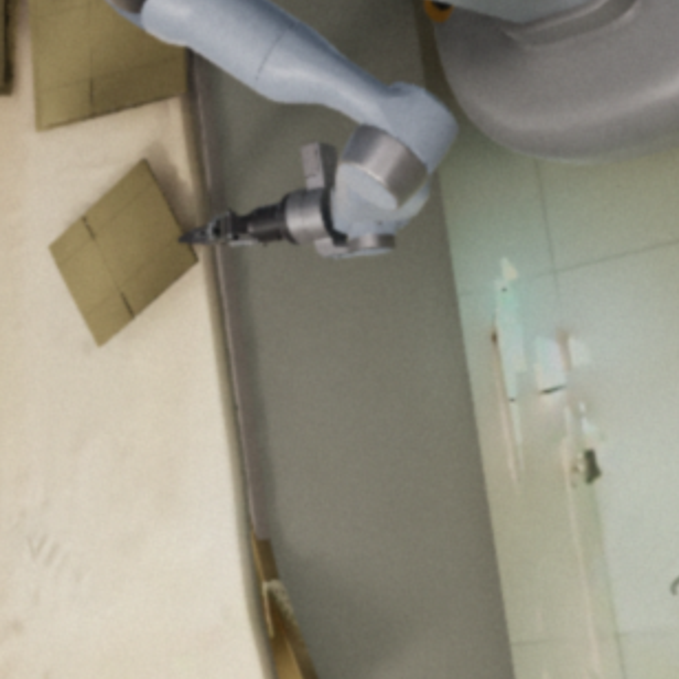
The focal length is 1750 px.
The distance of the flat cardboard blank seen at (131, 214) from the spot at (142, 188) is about 0.04 meters.
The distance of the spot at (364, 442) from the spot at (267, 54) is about 0.99 meters.
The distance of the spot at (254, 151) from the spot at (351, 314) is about 0.31 meters.
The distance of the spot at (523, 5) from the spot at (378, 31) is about 0.50 meters.
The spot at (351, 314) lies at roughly 2.75 meters from the camera.
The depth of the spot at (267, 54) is 1.83 meters.
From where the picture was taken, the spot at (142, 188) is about 2.41 meters away.
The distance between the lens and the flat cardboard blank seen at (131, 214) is 2.42 meters.
